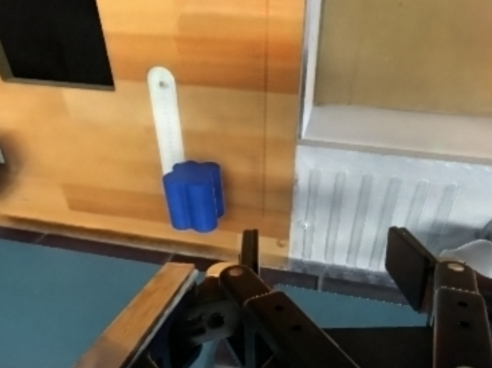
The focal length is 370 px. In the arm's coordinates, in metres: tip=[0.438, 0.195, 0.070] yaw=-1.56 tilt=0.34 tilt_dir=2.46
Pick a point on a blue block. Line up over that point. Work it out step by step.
Blue block: at (197, 194)
Going straight down, the gripper lands at: (332, 154)
Offset right in the picture ~ -0.086 m
Offset up in the picture ~ -0.020 m
Picture right, in the arm's axes = (cos(yaw), sin(yaw)) = (cos(-1.56), sin(-1.56)) = (0.011, -1.000)
Picture up, in the arm's axes = (-sin(yaw), cos(yaw)) = (1.000, 0.011)
Move = offset right * picture right + offset up * picture up = -0.086 * (0.011, -1.000) + (-0.020) * (1.000, 0.011) = (-0.021, 0.086) m
New position = tip + move = (0.438, 0.195) + (-0.021, 0.086) = (0.417, 0.281) m
Distance to move = sqrt((-0.021)**2 + 0.086**2) = 0.089 m
Lined up already (within 0.02 m)? 0.089 >= 0.02, so no
